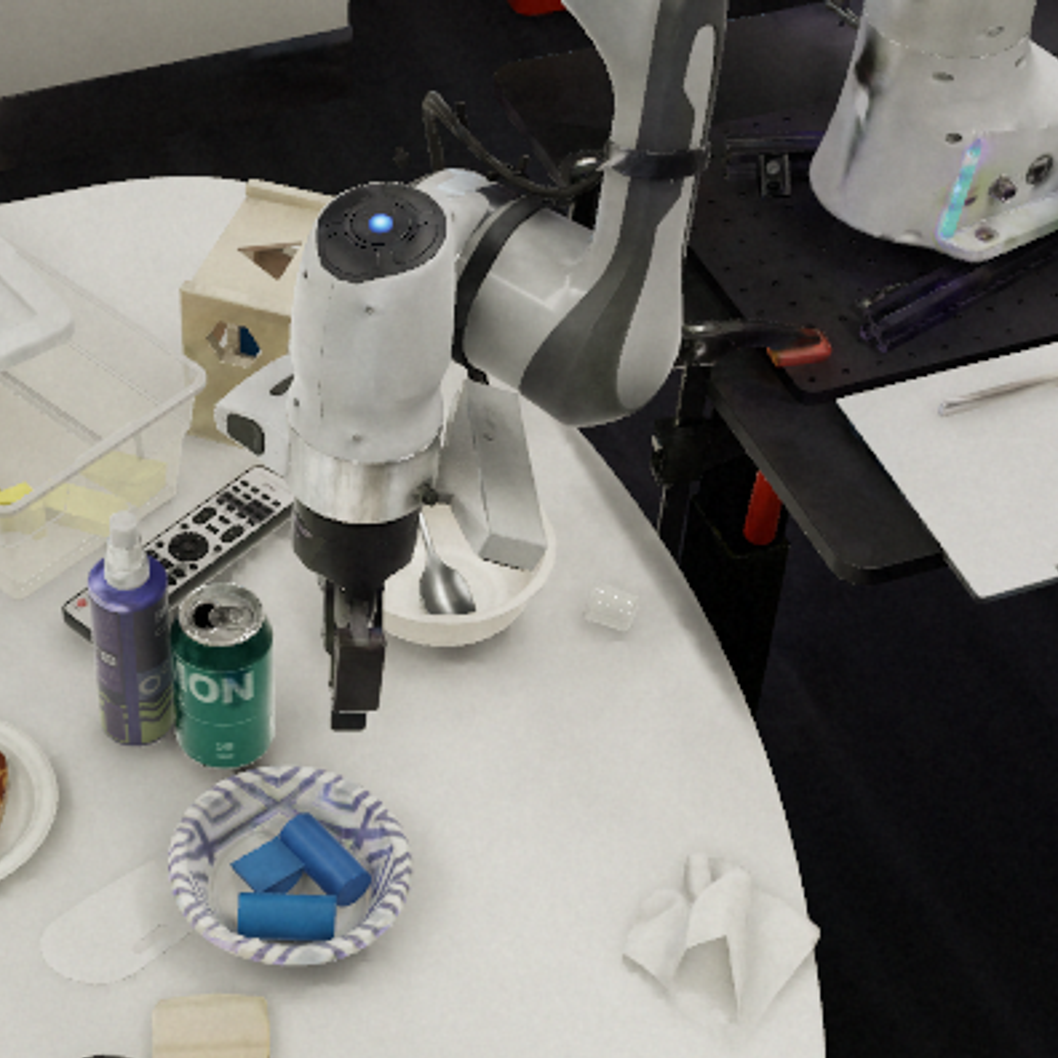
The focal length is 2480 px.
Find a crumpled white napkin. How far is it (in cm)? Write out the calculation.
Pixel: (679, 931)
Opposite edges: (652, 892), (778, 991)
Size in the image = √((778 - 652)² + (991 - 892)²) = 160 px
Actual size ≈ 9.9 cm
Depth = focal length · actual size / size in the image = 2480 · 9.9 / 160 = 153.4 cm
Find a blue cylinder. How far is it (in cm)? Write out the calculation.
Pixel: (316, 837)
Opposite edges: (287, 823), (361, 897)
Size in the image = √((361 - 287)² + (897 - 823)²) = 105 px
Actual size ≈ 6.6 cm
Depth = focal length · actual size / size in the image = 2480 · 6.6 / 105 = 155.9 cm
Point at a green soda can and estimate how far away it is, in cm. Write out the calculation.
Pixel: (223, 618)
Opposite edges: (221, 582), (221, 768)
Size in the image = 768 - 582 = 186 px
Actual size ≈ 12.6 cm
Depth = focal length · actual size / size in the image = 2480 · 12.6 / 186 = 168.0 cm
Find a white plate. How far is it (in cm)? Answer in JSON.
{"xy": [6, 848], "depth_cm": 158.3}
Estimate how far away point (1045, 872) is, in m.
2.508
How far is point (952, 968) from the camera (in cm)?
242.5
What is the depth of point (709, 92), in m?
1.293
